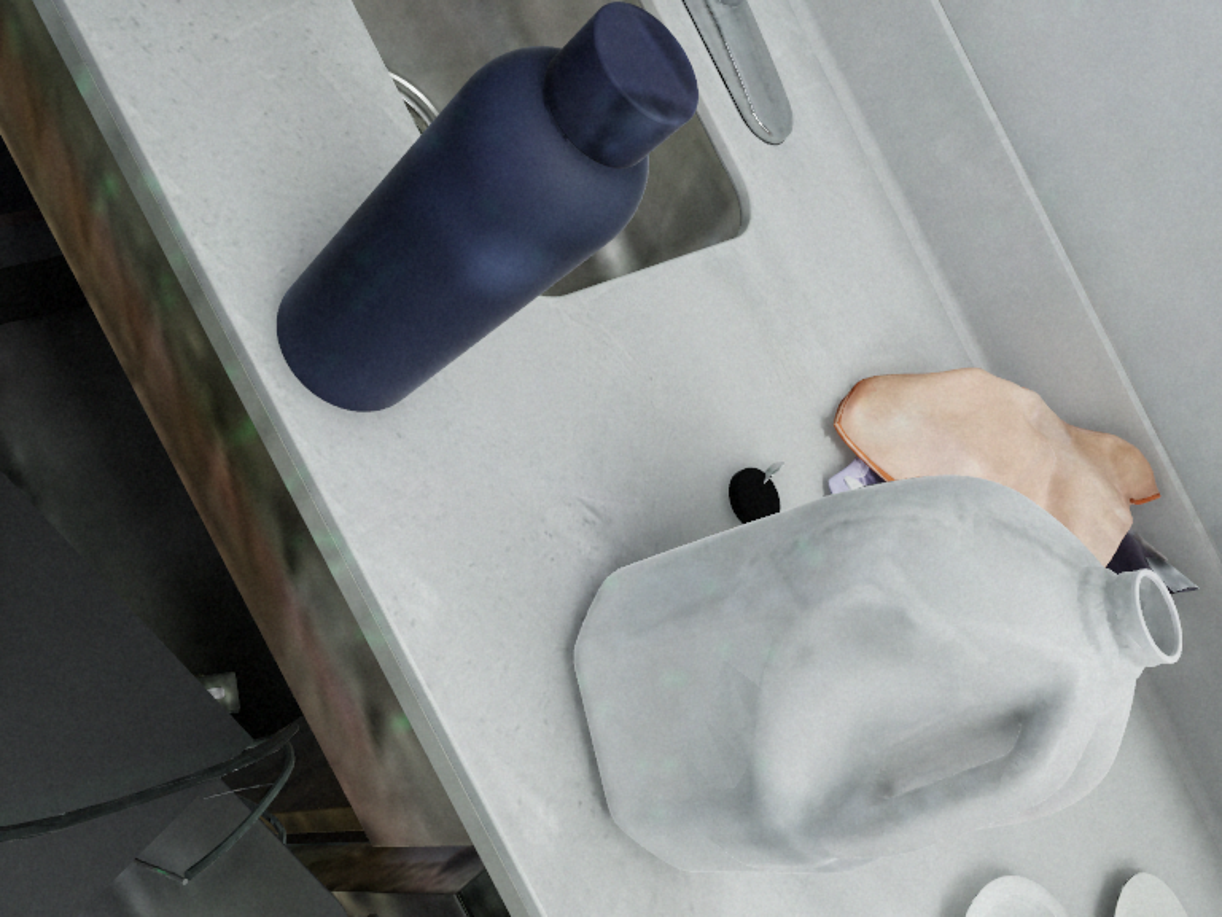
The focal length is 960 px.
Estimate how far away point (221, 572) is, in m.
1.249
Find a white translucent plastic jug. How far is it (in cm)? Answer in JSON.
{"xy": [847, 749], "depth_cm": 37.1}
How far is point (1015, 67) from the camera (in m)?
0.759
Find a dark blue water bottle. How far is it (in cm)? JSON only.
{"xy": [538, 199], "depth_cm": 30.6}
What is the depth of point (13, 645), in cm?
40.1
